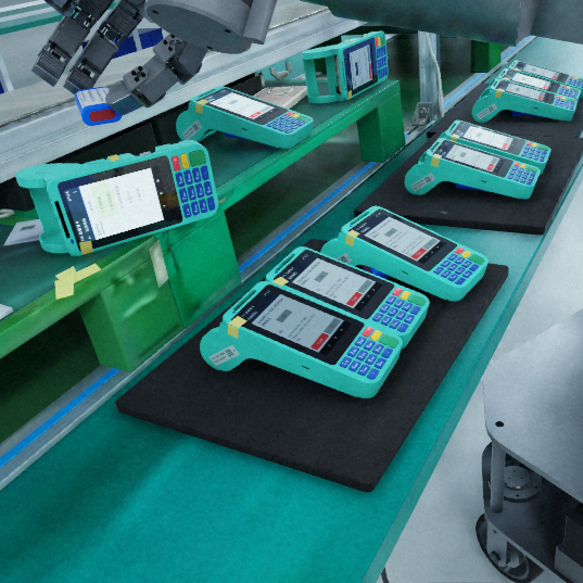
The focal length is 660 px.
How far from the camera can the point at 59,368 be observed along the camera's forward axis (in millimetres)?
682

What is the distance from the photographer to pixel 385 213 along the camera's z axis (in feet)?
2.438

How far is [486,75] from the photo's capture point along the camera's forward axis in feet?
4.963

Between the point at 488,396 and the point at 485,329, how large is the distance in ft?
1.338

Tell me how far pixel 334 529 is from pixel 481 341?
25.2cm

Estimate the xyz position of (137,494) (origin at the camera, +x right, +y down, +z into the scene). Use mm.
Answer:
(-116, 154, 505)

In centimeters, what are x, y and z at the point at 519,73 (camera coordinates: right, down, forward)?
(43.3, -41.1, 124.4)

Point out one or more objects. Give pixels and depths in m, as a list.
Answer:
- teal terminal (227,110): 0.861 m

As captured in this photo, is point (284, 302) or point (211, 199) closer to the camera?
point (284, 302)

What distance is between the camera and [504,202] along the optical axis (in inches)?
33.78

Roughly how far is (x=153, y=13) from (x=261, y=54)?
710 millimetres

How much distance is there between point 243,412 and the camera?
0.555 m

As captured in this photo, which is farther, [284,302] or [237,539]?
[284,302]

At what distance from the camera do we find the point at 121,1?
26.22 inches

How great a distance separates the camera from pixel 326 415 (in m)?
0.536

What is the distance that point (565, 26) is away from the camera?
34.0cm

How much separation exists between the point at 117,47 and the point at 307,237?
31.6 centimetres
